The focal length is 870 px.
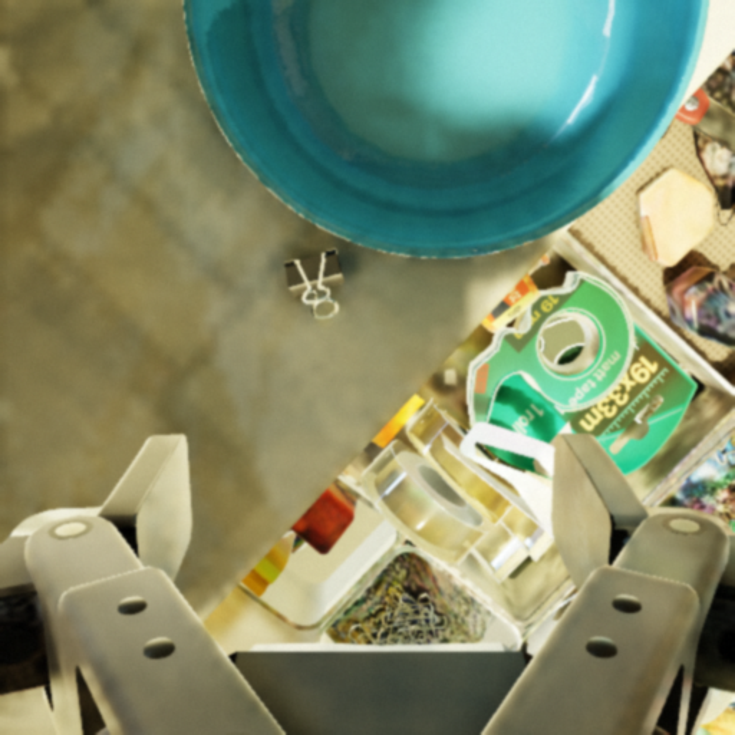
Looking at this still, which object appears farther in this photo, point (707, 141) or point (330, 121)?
point (707, 141)

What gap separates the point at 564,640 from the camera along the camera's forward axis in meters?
0.087

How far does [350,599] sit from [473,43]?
0.274m

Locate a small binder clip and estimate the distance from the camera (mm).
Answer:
[310, 270], 239 mm

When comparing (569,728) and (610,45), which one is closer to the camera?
(569,728)

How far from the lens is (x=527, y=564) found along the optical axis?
0.463 m

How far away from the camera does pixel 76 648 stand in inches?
3.57

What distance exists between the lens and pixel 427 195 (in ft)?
0.758

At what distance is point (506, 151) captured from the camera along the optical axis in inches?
9.15

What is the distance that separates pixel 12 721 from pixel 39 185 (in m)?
0.164

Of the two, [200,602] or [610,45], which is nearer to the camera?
[610,45]

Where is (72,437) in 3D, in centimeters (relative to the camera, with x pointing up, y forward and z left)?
(-2.0, 25.4, 8.7)

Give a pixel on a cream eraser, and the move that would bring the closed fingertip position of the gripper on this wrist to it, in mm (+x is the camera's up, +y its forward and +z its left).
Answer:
[686, 203], offset (101, 254, -156)

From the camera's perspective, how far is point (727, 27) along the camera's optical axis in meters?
0.232

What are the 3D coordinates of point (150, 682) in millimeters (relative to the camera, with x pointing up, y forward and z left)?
(-29, 81, 20)

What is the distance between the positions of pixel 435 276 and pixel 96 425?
108 mm

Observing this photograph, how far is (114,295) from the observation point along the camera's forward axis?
0.248 metres

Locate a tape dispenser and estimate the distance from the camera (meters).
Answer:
[461,470], 0.394 meters

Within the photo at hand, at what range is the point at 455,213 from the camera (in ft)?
0.741

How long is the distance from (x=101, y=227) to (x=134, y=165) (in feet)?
0.065
